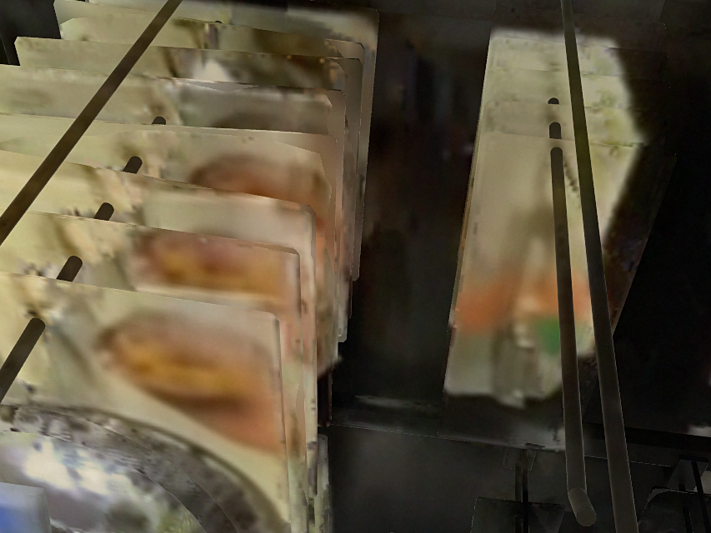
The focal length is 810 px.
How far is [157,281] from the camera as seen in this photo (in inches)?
11.39

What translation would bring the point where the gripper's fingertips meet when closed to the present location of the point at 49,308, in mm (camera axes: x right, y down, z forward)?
(-99, -6, 185)

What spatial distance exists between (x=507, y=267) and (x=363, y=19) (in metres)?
0.145

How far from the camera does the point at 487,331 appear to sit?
0.429 m

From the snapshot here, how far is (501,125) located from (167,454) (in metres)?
0.201

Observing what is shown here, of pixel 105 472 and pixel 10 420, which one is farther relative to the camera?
pixel 105 472

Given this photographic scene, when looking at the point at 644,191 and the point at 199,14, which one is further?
the point at 199,14

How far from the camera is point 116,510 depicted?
0.336 metres

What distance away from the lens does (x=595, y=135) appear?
1.187 ft

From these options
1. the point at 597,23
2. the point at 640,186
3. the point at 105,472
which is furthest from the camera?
the point at 597,23

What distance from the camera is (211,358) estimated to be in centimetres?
26.5

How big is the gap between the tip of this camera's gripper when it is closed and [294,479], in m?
0.299

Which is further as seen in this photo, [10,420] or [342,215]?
[342,215]

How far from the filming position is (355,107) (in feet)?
1.253

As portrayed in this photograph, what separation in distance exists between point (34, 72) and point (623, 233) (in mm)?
270

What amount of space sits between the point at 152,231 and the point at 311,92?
0.340 feet

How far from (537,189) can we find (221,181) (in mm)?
139

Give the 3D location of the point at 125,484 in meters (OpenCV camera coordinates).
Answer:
(-0.091, 0.086, 0.321)

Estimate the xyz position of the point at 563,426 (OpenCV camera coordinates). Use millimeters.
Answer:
(124, 96, 478)

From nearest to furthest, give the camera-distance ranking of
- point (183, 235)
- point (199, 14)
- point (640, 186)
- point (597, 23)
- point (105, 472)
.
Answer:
point (183, 235) → point (105, 472) → point (640, 186) → point (597, 23) → point (199, 14)

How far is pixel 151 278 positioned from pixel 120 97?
104 millimetres

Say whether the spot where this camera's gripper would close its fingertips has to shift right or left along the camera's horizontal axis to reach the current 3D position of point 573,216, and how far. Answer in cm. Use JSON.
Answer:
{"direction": "right", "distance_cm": 9.8}

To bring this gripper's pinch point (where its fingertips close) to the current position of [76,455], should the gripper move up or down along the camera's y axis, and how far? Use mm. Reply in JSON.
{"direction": "down", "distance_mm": 53}

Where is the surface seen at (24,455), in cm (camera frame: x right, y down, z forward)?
(-12.8, 7.3, 31.7)

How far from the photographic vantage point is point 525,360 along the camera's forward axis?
17.30 inches

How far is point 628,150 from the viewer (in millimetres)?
341

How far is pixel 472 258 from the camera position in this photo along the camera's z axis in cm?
39.7
